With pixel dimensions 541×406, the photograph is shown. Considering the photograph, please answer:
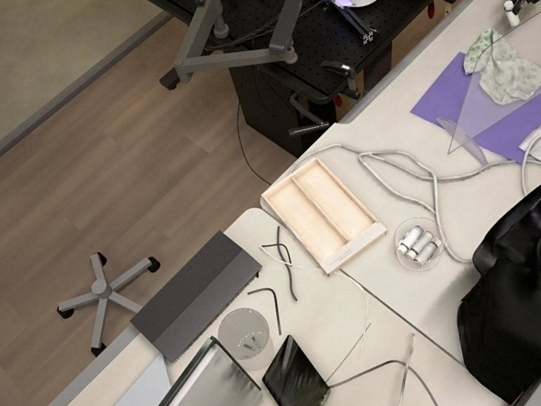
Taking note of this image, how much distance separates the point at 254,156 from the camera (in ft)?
8.161

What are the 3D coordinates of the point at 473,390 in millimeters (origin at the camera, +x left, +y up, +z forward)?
(-427, -396, 1221)

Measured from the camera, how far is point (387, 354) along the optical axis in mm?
1286

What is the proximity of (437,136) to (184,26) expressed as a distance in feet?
5.903

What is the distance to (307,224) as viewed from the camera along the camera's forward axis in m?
1.470

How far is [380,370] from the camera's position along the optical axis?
50.05 inches

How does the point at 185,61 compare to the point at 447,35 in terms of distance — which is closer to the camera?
the point at 185,61

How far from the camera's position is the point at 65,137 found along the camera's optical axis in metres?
2.709

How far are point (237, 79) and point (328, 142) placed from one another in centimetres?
81.9

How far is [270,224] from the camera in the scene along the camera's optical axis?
149.3 cm

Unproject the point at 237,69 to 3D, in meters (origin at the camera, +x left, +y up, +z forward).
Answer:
(0.124, 0.508, 2.211)

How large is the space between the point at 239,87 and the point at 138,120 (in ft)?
2.006

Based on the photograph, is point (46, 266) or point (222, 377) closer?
point (222, 377)

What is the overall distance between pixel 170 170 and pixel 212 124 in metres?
0.283

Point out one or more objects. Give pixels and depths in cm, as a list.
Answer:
- wooden tray (325, 237): 144.6 cm
- purple sheet (495, 141): 150.5 cm
- dark grey box (187, 300): 136.8 cm
- monitor (216, 398): 98.1 cm

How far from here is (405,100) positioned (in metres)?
1.616

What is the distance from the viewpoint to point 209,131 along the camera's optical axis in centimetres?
259.2

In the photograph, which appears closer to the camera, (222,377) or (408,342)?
(222,377)
